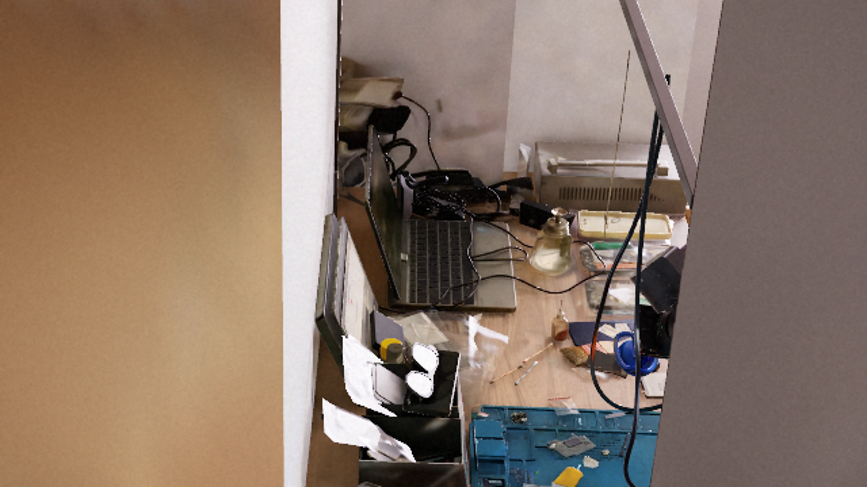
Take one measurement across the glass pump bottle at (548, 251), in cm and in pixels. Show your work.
Actual span ≈ 6.6 cm
Edge pixels: (532, 249), (571, 254)
Span in pixels = √((571 - 532)² + (254 - 249)²) = 39 px
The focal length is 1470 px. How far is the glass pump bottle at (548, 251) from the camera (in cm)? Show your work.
Distance = focal length · actual span / span in pixels = 1470 · 6.6 / 39 = 248.8 cm
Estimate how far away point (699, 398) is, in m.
1.439
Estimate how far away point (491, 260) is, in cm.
247.2
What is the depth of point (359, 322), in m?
2.159
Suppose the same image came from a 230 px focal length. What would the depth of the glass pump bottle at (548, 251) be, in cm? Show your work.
Distance = focal length · actual span / span in pixels = 230 · 6.6 / 39 = 38.9 cm
